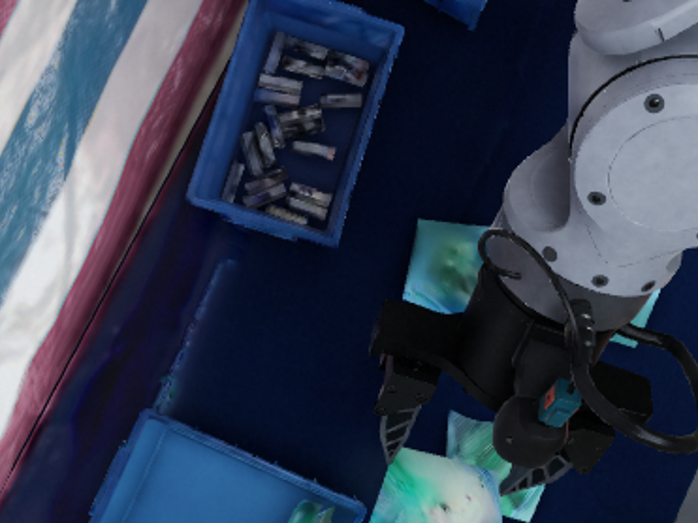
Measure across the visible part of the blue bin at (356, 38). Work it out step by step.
Real size: about 9.5 cm
Opposite edges: (220, 91), (368, 137)
Apparent size = sqrt((368 - 220)^2 + (137 - 91)^2) = 155 px
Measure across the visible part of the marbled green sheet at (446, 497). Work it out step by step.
Real size: about 6.7 cm
Opposite edges: (380, 491), (500, 502)
Apparent size = sqrt((500 - 380)^2 + (502 - 491)^2) = 121 px
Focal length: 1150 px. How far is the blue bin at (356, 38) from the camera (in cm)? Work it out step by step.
Depth = focal length * real size / apparent size = 1150 * 9.5 / 155 = 70.5 cm
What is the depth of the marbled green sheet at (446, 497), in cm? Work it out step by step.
Depth = focal length * real size / apparent size = 1150 * 6.7 / 121 = 63.7 cm
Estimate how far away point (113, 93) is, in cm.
67.4
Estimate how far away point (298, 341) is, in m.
0.749
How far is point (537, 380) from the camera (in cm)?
50.2
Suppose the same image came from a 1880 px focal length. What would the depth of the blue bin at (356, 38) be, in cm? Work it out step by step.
Depth = focal length * real size / apparent size = 1880 * 9.5 / 155 = 115.2 cm
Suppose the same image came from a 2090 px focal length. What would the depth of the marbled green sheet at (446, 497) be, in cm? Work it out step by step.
Depth = focal length * real size / apparent size = 2090 * 6.7 / 121 = 115.7 cm
